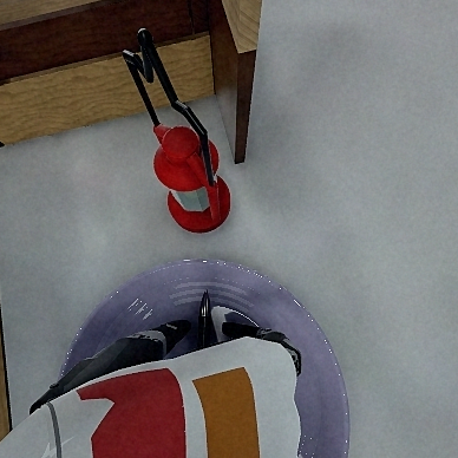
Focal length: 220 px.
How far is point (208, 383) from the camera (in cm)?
6.1
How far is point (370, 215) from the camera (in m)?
0.20
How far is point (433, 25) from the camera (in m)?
0.23
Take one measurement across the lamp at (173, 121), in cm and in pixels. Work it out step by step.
True size: about 13.0 cm
Opposite edges: (146, 29), (207, 232)
Size in the image = sqrt((207 - 146)^2 + (232 - 29)^2) = 212 px
